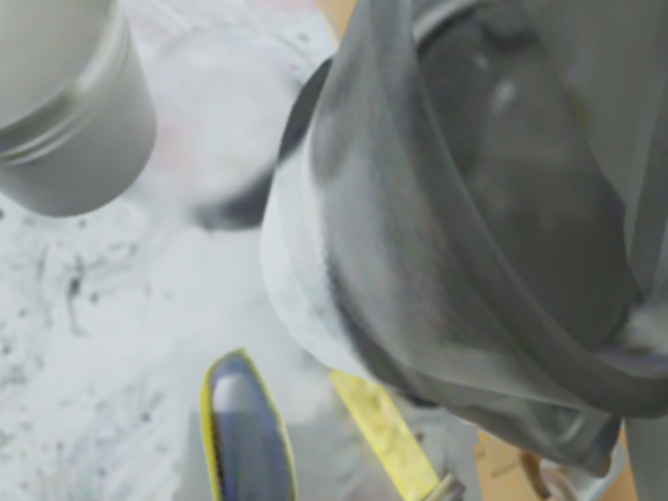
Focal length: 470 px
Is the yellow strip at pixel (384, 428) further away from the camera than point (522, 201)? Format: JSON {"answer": true}
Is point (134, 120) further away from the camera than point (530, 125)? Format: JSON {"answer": true}
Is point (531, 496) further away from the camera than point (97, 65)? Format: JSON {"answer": true}
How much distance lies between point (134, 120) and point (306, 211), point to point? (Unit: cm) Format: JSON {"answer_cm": 6.4}
